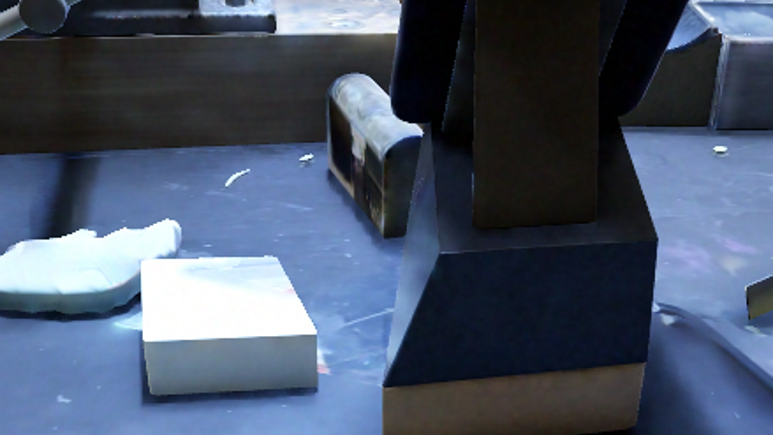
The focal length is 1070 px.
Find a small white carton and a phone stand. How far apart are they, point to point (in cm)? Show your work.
Small white carton: pixel (236, 331), depth ≈ 27.0 cm
Phone stand: pixel (525, 275), depth ≈ 23.9 cm
Offset across the image ≈ 7.3 cm
Depth offset = 27.0 − 23.9 = 3.1 cm
Distance = √(offset across the image² + depth offset²) = √(7.3² + 3.1²) = 7.9 cm
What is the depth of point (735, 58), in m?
0.441
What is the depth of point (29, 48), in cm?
38.0
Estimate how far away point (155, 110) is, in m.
0.402
